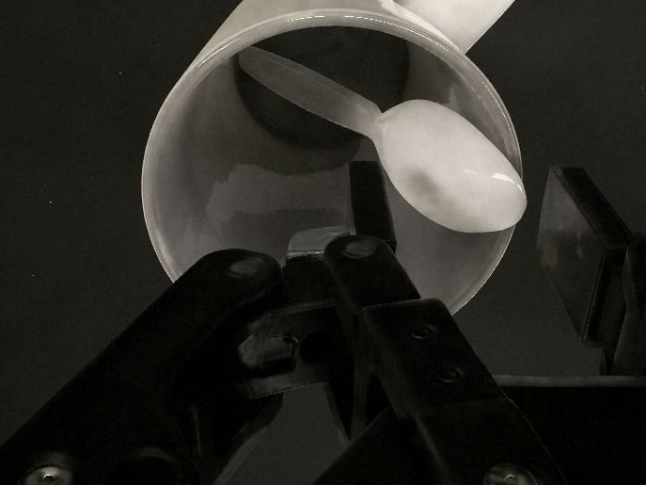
**Question:** Estimate how far from the lens point (527, 227) is.
**Answer:** 32.8 cm

**Question:** At what distance from the camera does the white utensil at (467, 164) appear?
**Answer:** 17.9 cm

**Question:** Next, the distance between the white utensil at (467, 164) and point (527, 227).
**Answer:** 15.8 cm

**Question:** depth from camera for point (336, 308)
**Answer:** 12.5 cm

**Question:** What's the camera depth reading for point (232, 398)?
**Answer:** 12.9 cm

**Question:** Estimate the distance that separates point (347, 383) and point (277, 250).
**Answer:** 10.3 cm

**Question:** depth from camera for point (277, 250)
**Answer:** 23.4 cm

